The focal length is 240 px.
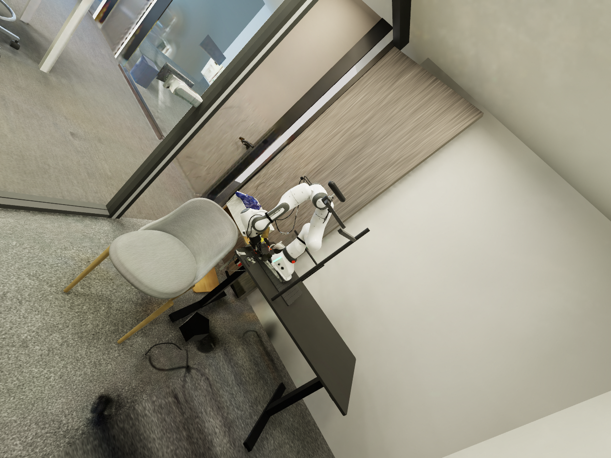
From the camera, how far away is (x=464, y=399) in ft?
6.09

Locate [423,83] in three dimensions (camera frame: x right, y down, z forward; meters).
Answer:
(1.002, -1.242, 2.047)

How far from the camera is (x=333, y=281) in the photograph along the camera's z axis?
2282 mm

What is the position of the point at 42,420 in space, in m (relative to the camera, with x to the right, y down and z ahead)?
(-1.123, 0.815, 1.025)

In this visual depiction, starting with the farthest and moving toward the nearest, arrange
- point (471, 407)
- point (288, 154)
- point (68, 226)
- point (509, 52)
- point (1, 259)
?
1. point (288, 154)
2. point (471, 407)
3. point (68, 226)
4. point (509, 52)
5. point (1, 259)

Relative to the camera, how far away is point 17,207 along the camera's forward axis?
56.32 inches

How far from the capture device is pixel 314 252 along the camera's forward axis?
7.766 feet

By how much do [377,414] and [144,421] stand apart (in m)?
1.77

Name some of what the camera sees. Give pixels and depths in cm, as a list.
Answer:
- grey chair [153, 272]: 130.7 cm

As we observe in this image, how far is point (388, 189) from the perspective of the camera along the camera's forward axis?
2.15 meters

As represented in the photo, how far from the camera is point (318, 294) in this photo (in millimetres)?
2329

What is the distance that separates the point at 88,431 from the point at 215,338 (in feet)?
2.97

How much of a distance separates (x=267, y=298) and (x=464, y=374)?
1674mm

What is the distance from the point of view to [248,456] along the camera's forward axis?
159.8 cm

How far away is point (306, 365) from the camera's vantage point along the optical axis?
233.0 centimetres

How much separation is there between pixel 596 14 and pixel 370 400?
2.70 meters

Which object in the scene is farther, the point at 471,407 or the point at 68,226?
the point at 471,407

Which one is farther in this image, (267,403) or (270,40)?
(267,403)
